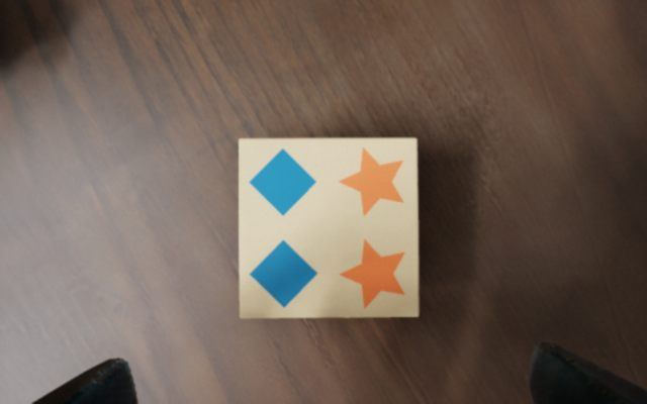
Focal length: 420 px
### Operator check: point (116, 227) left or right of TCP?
left

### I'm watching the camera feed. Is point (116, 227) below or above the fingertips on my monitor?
above

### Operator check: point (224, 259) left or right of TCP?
left

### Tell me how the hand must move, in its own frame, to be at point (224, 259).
left by 3.9 cm, down by 1.3 cm, forward by 7.2 cm

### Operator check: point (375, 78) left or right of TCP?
right

